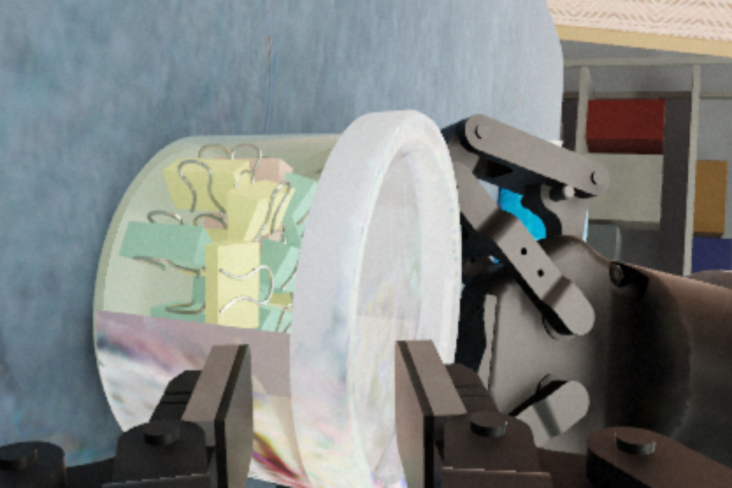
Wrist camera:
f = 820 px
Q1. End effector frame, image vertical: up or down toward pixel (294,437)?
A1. Down.

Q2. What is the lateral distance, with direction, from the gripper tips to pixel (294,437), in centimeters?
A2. Left: 0.6 centimeters.

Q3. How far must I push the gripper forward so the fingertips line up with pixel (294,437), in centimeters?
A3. 2.1 centimeters.

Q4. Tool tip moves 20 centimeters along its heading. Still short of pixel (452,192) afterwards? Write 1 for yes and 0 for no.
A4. 0

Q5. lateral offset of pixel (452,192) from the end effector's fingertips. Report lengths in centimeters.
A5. Right: 3.8 centimeters.

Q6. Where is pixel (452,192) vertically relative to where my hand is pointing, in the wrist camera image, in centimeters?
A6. Up: 2.6 centimeters.

